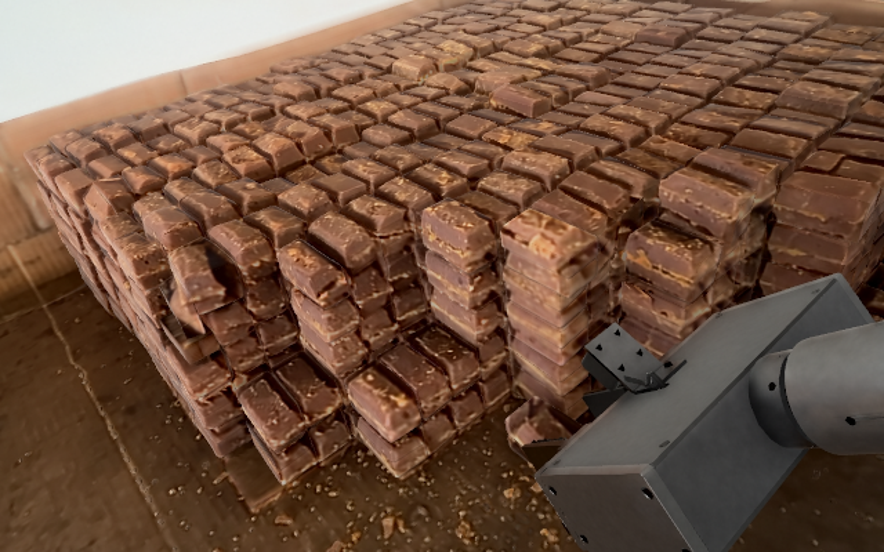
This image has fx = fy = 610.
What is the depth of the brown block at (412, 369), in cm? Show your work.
Real size ≈ 6.1 cm
Edges: (393, 345), (441, 406)
Apparent size = √((441 - 393)² + (406 - 345)²) = 78 px
Distance from the camera = focal length · real size / apparent size = 610 · 6.1 / 78 = 47.7 cm
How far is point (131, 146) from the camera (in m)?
0.59
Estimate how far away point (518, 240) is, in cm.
40.5
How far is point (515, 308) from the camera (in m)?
0.45
